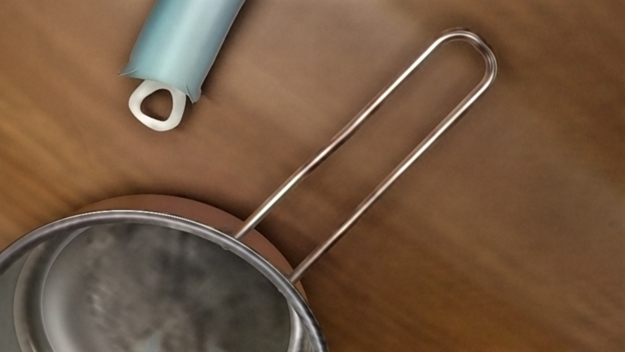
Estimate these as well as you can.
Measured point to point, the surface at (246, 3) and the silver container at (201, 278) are 3.0 inches apart.
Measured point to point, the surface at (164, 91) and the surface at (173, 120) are 0.3 inches apart.
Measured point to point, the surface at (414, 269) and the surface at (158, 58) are 3.5 inches apart.
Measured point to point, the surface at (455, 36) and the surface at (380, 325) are 3.6 inches apart.
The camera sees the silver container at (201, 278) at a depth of 6.9 inches.
